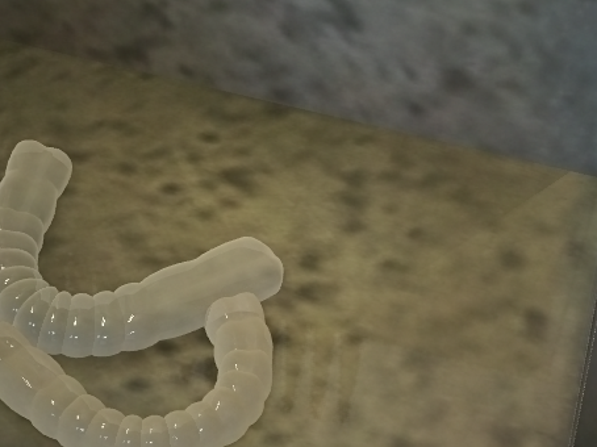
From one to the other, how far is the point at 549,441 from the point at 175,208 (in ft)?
0.327

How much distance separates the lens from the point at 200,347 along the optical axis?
36.6 cm

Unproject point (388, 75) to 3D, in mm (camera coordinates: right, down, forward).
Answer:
(21, -34, 404)

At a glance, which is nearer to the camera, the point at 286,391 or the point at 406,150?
the point at 286,391

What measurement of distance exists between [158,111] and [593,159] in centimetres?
10.3

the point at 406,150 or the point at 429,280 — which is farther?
the point at 406,150

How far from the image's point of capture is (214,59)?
415mm

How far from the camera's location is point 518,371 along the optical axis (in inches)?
14.45

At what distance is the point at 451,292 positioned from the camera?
1.251 feet

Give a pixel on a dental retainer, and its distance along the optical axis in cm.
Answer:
[79, 410], 34.1 cm

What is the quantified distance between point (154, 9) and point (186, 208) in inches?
1.96

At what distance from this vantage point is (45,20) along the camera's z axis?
0.420m

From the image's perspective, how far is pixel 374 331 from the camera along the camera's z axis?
0.372 meters

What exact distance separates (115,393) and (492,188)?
105mm

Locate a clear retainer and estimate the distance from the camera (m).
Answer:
(158,317), 0.359 m

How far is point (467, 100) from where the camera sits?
1.322ft

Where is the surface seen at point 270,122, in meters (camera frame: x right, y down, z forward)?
(-0.007, -0.024, 0.414)

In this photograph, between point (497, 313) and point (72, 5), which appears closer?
point (497, 313)

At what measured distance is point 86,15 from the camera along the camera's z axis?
415 mm
